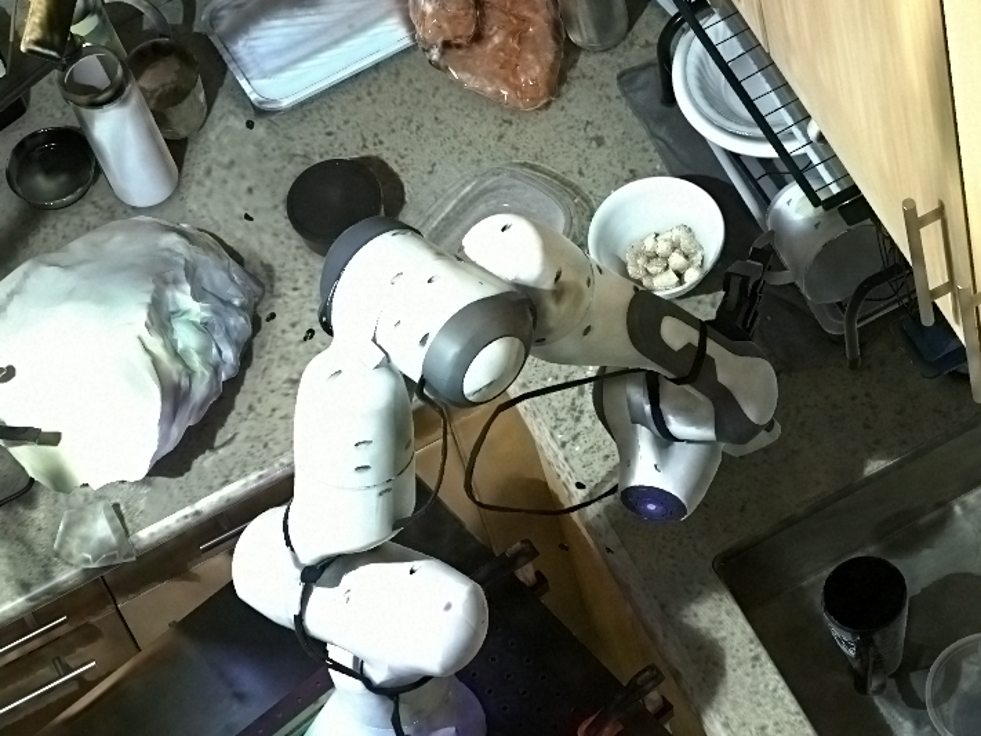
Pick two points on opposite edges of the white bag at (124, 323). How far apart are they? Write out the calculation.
Real size ≈ 31.7 cm
Edge pixels: (7, 448), (209, 234)
Size in pixels = sqrt((209 - 7)^2 + (448 - 234)^2) = 294 px
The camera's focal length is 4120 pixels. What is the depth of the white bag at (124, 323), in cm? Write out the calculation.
Distance = focal length * real size / size in pixels = 4120 * 31.7 / 294 = 444.2 cm
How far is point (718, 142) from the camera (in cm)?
442.3
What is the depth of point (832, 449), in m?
4.333
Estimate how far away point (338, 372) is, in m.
3.696
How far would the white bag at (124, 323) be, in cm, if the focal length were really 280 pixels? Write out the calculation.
Distance = focal length * real size / size in pixels = 280 * 31.7 / 294 = 30.2 cm
